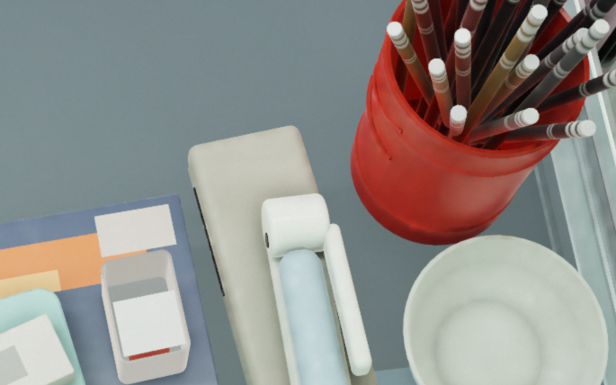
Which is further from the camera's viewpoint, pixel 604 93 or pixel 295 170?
pixel 604 93

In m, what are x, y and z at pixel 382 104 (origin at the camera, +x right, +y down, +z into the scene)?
(0.032, -0.037, 0.578)

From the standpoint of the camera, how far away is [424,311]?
2.072ft

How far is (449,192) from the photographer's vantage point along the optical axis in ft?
1.951

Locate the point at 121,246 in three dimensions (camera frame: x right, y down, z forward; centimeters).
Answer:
(-8.4, 2.5, 62.8)

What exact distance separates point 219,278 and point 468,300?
118 millimetres

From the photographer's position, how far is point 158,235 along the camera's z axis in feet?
2.074

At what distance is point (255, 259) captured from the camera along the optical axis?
0.618m

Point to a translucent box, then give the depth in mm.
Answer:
[144,291], 620 mm

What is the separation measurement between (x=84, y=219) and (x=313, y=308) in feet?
0.392

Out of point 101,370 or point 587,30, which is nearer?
point 587,30

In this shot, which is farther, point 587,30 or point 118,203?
point 118,203

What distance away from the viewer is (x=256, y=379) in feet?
1.964

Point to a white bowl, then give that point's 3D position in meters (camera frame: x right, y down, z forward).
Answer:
(511, 357), at (0.095, 0.077, 0.641)

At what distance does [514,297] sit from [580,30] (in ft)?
0.592

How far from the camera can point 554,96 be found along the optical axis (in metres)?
0.561

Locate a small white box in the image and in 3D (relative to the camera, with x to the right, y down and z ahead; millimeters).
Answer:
[10, 384], at (-119, 77, 560)

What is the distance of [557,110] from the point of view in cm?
60.2

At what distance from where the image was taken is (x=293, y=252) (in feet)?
1.965

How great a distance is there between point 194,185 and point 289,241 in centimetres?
6.9

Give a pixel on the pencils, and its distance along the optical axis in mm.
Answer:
[477, 11], 509 mm

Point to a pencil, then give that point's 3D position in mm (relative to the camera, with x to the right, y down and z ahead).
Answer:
(465,51), at (57, -51, 495)
